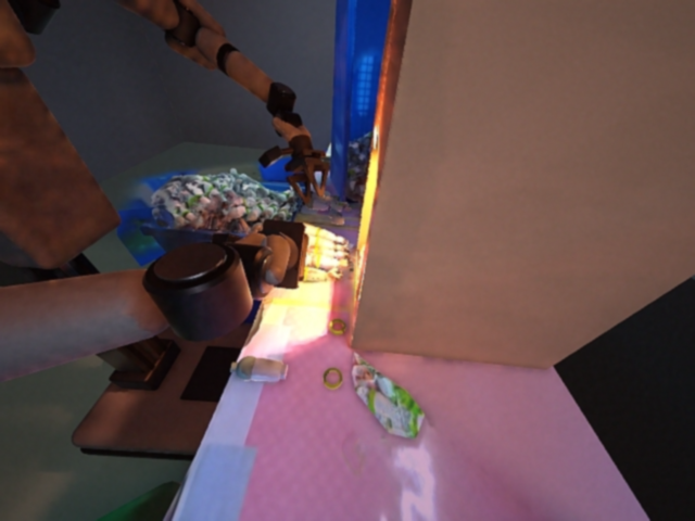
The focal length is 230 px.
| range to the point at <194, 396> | 80.8 centimeters |
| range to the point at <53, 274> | 49.1 centimeters |
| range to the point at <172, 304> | 15.3 centimeters |
